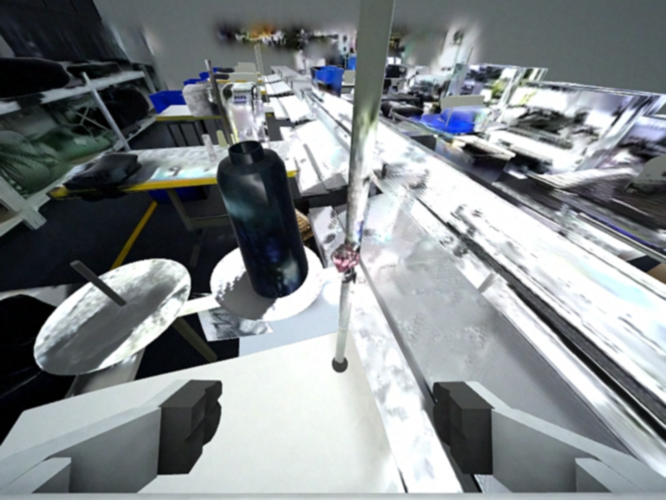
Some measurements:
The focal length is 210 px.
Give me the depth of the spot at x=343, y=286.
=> ~12.5in
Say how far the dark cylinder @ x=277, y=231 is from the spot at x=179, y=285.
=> ~5.8in
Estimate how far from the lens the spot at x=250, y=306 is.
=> ~8.6in
